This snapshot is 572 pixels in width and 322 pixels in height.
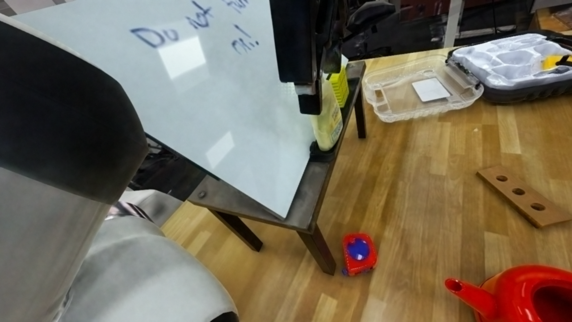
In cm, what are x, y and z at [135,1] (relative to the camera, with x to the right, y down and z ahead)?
(-18.1, -19.1, 24.1)

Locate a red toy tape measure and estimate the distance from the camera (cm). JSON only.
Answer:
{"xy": [365, 255], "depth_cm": 32.0}

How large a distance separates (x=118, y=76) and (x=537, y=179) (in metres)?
0.616

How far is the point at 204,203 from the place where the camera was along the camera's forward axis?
0.285 m

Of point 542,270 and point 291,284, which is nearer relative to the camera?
point 542,270

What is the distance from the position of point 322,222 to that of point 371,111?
0.396 m

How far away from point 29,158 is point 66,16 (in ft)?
0.771

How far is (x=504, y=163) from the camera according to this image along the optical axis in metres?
0.378

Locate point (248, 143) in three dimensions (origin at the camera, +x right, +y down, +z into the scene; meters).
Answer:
(-0.043, -0.020, 0.231)

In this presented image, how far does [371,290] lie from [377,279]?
0.020 meters

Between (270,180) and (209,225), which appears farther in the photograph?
(209,225)

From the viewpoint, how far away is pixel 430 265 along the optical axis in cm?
30.8

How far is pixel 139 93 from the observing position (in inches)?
7.74

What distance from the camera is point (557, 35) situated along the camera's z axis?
52.2 centimetres

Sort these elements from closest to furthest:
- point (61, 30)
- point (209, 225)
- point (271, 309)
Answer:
point (61, 30) → point (271, 309) → point (209, 225)

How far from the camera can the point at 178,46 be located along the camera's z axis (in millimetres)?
243

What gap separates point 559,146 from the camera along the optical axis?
1.202 ft

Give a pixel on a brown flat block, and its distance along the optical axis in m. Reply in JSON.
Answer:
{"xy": [490, 175], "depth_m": 0.360}

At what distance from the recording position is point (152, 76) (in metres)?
0.210
